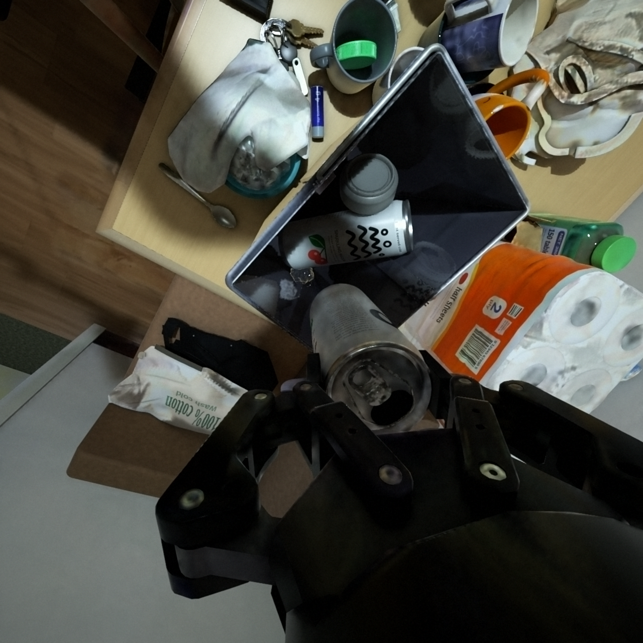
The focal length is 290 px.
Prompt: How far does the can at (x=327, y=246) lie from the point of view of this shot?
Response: about 324 millimetres

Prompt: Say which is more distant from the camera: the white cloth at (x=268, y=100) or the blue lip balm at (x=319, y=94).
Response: the blue lip balm

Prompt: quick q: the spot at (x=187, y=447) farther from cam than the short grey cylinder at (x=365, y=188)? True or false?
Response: true

